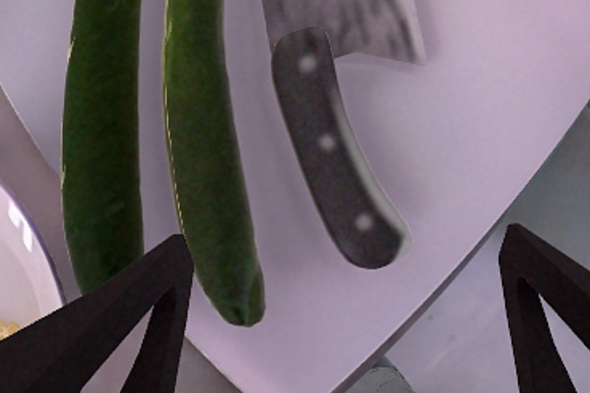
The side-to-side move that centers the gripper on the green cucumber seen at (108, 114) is 10.7 centimetres to the left.
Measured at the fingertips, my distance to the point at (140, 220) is 11.8 centimetres.
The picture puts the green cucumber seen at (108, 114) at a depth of 17.6 centimetres.
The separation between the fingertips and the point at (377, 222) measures 7.8 centimetres.
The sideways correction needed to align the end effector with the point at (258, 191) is 4.2 centimetres to the left.
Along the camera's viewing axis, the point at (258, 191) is 21.1 centimetres out.
